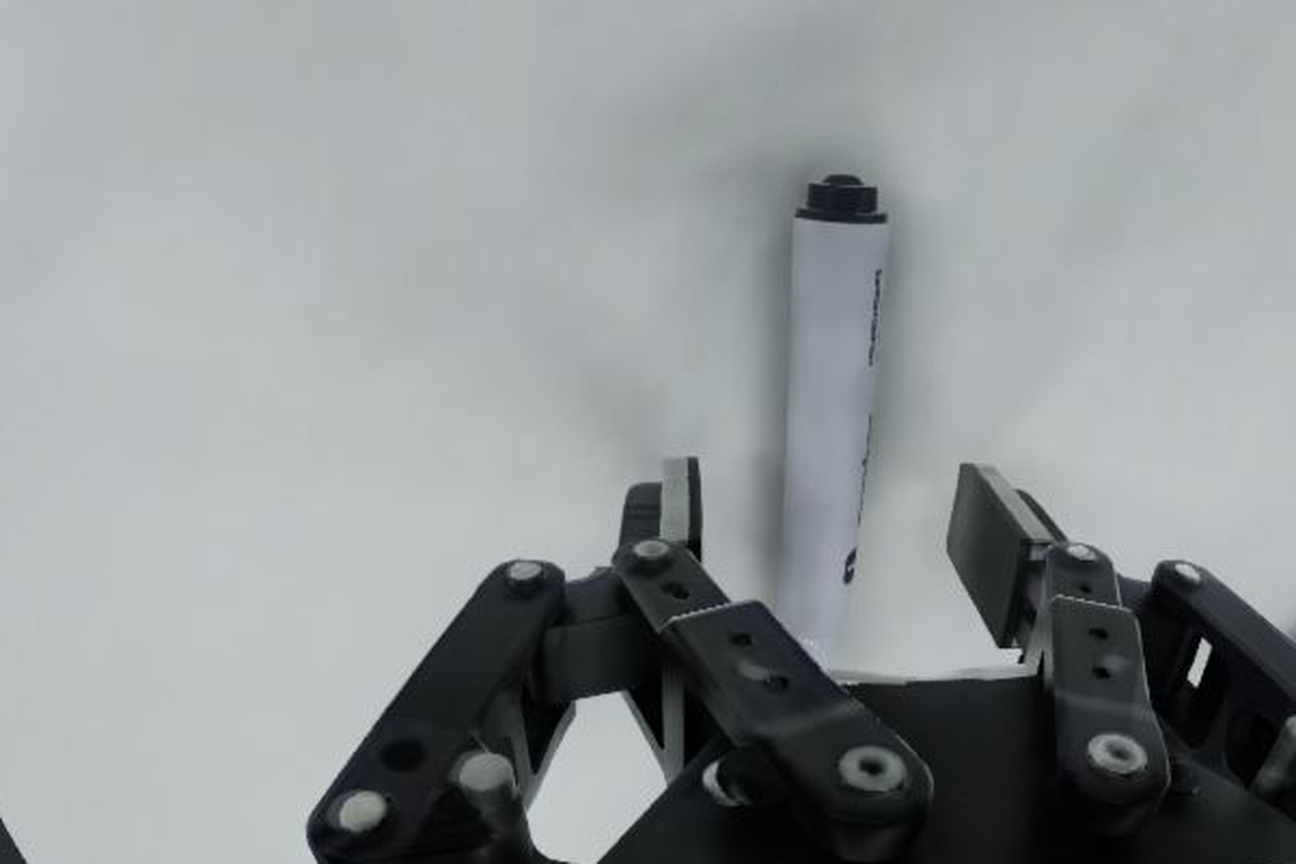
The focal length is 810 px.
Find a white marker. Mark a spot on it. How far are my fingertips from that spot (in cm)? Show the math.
Where the fingertips would meet: pixel (824, 496), depth: about 16.8 cm
White marker: pixel (835, 326), depth: about 14.3 cm
Ahead = object depth - fingertip depth = 14.3 - 16.8 = -2.5 cm
Right of the fingertips: about -0.2 cm
Down from the fingertips: about -3.0 cm
Total distance = sqrt(ahead^2 + right^2 + down^2) = sqrt((-2.5)^2 + (-0.2)^2 + (-3.0)^2) = 3.9 cm
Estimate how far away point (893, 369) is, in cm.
16.4
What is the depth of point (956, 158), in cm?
14.2
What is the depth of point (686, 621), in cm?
9.7
